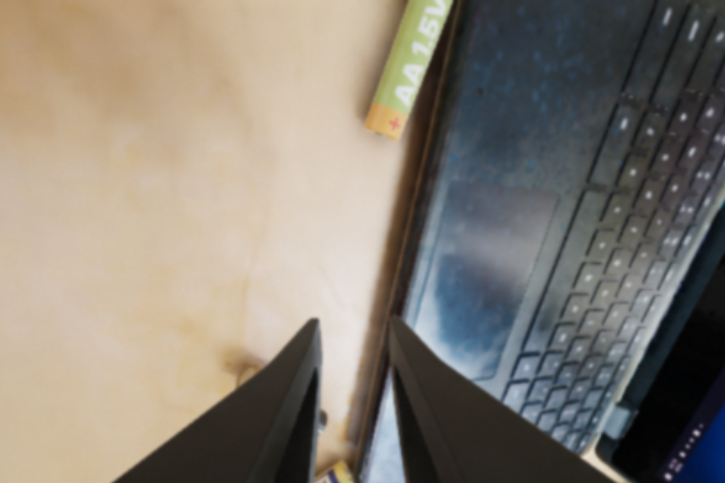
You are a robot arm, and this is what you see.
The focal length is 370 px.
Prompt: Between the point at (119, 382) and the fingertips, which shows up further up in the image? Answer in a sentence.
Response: In the image, the fingertips appear further up.

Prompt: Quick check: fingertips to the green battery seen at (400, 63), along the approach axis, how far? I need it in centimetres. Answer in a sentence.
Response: Measured along the approach axis, the fingertips are short of the green battery seen at (400, 63) by 5.6 cm.

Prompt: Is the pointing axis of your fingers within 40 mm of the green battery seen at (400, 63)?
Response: no

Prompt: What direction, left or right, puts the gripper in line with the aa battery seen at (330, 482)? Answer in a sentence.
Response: In this image, the aa battery seen at (330, 482) sits on the gripper's left.

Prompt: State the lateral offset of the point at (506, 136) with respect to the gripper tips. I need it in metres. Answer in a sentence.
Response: The side offset from the fingertips to the point at (506, 136) works out to 0.063 m to the right.

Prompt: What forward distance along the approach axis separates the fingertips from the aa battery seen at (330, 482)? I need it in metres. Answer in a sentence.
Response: The gripper's remaining advance to be level with the aa battery seen at (330, 482) is 0.024 m.

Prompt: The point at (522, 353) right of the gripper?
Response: yes

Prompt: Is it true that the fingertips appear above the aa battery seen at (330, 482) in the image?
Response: Yes.

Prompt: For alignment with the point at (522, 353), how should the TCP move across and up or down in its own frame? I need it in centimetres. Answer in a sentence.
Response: It's 9.8 cm to the right and 7.4 cm down in the gripper's frame.

